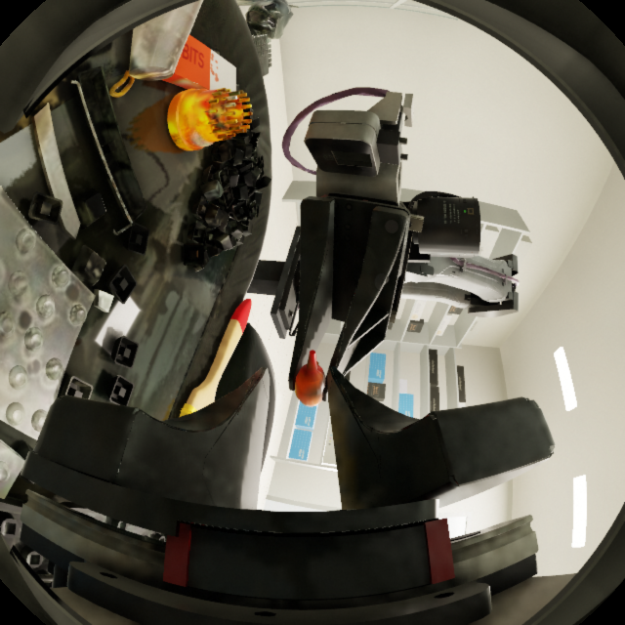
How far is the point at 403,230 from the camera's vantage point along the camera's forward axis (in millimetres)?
156

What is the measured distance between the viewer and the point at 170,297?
204 mm

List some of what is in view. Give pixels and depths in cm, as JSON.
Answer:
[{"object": "long black keycap", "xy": [127, 196], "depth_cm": 13.8}, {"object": "orange bit holder", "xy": [203, 125], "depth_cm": 15.8}, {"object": "flat whitish strip", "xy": [57, 170], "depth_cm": 8.2}, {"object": "wooden paintbrush", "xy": [215, 374], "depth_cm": 27.1}]

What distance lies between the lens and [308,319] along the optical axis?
174 mm

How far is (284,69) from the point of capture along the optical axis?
1344mm

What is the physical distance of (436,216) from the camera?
0.22 metres

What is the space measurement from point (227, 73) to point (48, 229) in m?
0.21

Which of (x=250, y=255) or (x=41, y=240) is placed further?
(x=250, y=255)

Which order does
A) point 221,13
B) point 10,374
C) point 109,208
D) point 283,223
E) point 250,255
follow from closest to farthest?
point 10,374, point 109,208, point 221,13, point 250,255, point 283,223

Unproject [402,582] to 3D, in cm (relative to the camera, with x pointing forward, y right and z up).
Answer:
(1.9, 0.9, -2.8)

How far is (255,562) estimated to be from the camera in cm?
2.1

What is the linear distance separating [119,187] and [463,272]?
379mm

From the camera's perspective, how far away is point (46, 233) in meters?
0.09

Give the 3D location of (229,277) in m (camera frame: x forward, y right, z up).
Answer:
(0.305, -0.093, 0.039)

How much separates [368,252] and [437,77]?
190.3cm

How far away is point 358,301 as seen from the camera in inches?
6.62

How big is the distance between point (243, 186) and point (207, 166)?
0.143 ft

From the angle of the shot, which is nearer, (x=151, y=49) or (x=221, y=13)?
(x=151, y=49)
